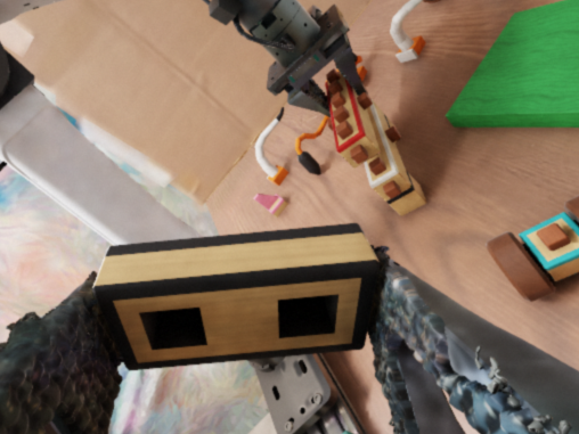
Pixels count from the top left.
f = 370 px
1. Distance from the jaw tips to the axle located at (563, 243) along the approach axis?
Looks like 12.0 centimetres.
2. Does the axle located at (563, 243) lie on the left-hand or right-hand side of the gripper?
The answer is right.
